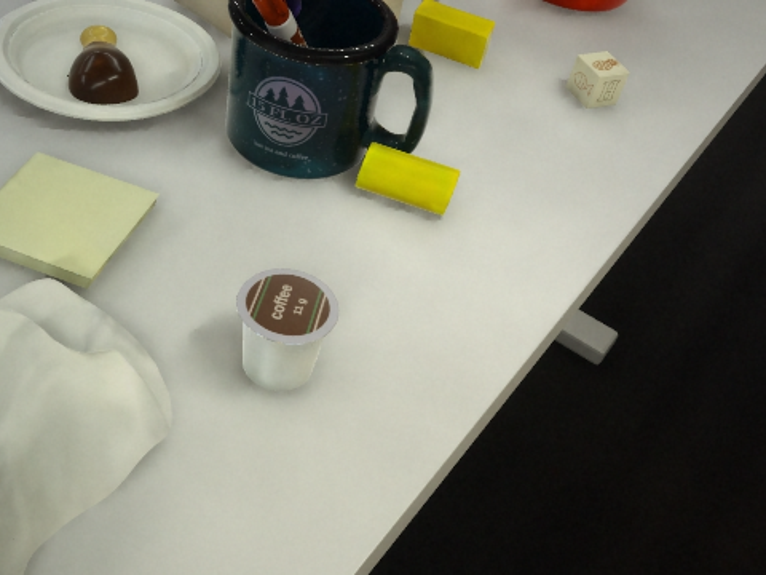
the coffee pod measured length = 0.062 m
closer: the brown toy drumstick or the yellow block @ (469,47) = The brown toy drumstick
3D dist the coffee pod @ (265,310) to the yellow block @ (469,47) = 0.360 m
